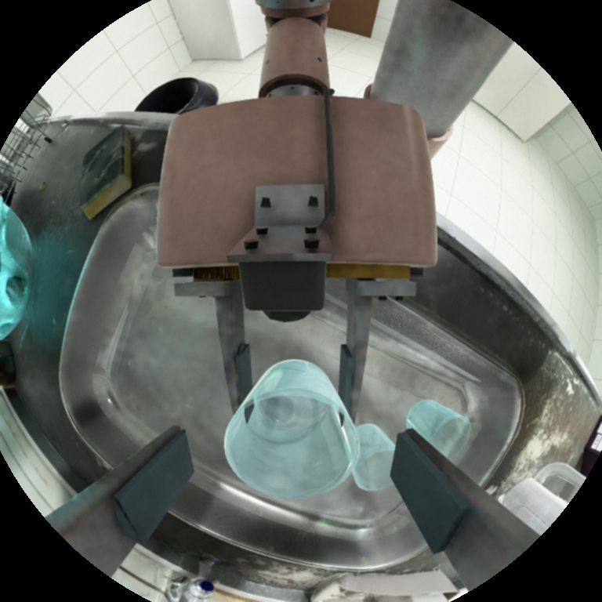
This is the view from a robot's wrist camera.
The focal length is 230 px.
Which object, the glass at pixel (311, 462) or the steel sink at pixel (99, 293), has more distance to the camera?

The more distant is the steel sink.

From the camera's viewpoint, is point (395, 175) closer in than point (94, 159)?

Yes.

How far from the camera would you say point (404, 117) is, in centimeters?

Point (404, 117) sits about 7.9 centimetres away.

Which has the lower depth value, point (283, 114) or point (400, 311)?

Going with point (283, 114).

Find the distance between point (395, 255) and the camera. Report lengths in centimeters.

Looks like 8.9 centimetres.

